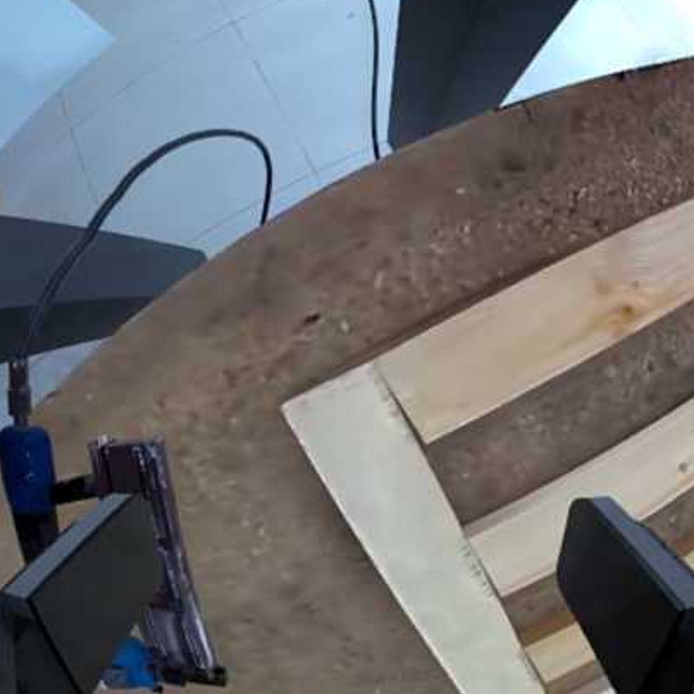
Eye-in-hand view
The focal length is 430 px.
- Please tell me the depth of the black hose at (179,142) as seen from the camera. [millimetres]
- 513 mm.
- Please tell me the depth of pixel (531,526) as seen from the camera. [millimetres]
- 288 mm.
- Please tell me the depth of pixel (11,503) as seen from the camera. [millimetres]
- 284 mm.
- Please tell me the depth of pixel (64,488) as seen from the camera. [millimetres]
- 300 mm.
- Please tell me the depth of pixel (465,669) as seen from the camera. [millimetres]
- 309 mm.
